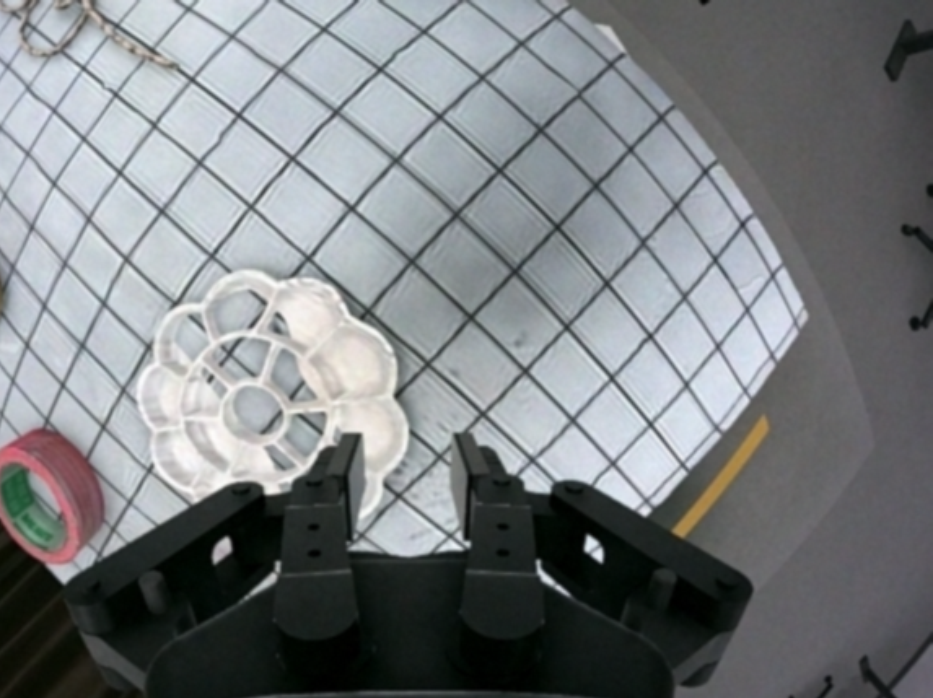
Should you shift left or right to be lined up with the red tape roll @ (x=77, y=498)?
left
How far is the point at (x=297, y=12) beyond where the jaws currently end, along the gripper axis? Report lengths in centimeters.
12.6cm
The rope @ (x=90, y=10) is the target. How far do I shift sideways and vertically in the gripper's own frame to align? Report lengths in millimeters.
233mm to the left, 285mm up
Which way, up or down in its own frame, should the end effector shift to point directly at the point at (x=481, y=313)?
up
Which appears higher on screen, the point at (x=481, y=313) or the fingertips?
the point at (x=481, y=313)
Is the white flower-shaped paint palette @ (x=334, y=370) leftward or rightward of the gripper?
left
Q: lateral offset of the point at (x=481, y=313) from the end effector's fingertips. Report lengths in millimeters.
44mm to the right
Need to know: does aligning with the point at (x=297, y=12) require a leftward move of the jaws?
yes
